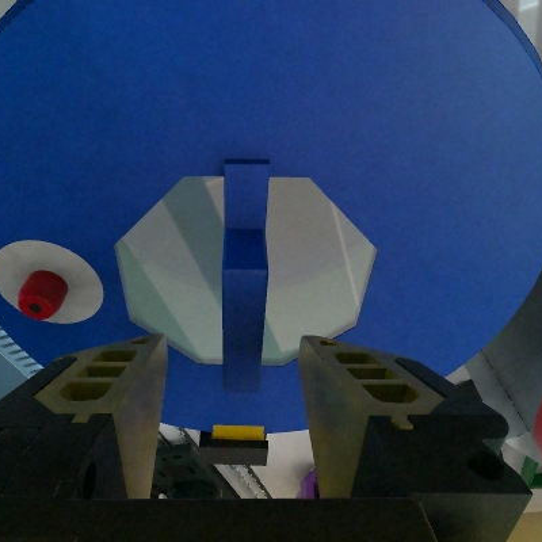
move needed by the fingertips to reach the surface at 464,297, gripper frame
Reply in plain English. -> Head 3.6 inches right, 0.3 inches up and 0.8 inches forward.
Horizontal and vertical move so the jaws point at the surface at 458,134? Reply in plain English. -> Slide 2.6 inches right and 2.8 inches up.
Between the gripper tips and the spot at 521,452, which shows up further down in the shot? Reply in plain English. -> In the shot, the spot at 521,452 appears further down.
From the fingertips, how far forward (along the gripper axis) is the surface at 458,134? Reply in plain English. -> 0.3 inches forward.
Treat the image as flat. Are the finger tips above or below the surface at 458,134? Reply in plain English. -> In the image, the finger tips are below the surface at 458,134.
